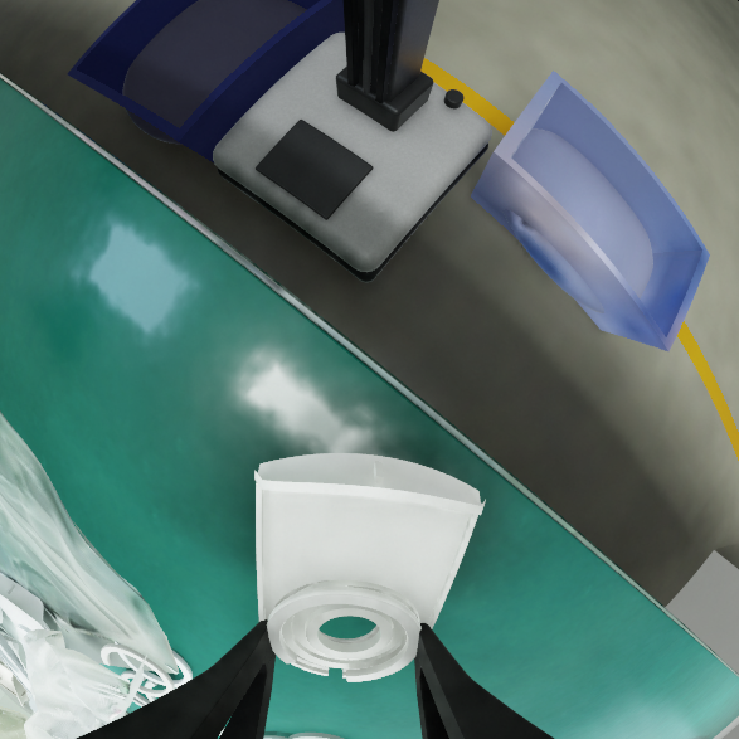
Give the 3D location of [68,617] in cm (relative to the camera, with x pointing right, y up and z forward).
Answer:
(-17.4, -14.2, 12.5)

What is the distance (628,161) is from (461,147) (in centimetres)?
42.6

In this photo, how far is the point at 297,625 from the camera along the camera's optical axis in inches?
3.66

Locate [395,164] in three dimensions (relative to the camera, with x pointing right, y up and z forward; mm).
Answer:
(55, 421, 672)

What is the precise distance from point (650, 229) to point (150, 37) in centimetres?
155.3

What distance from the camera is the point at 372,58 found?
462 mm

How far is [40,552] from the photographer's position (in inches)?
4.39

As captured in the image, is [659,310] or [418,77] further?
[659,310]

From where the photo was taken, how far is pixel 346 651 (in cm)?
9.4

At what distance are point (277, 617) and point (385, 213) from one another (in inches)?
28.19

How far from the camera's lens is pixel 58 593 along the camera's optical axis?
0.399 ft

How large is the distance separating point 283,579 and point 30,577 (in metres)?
0.18

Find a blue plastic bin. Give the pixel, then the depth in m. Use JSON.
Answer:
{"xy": [647, 257], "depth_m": 0.768}

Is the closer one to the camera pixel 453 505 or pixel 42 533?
pixel 453 505

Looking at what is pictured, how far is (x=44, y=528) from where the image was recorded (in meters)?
0.10

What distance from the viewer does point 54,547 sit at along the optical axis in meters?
0.10

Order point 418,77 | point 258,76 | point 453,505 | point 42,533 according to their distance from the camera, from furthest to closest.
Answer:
1. point 258,76
2. point 418,77
3. point 42,533
4. point 453,505

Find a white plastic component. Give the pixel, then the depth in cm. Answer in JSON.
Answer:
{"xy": [392, 509], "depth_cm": 8.7}

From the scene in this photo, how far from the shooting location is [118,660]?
0.425 feet
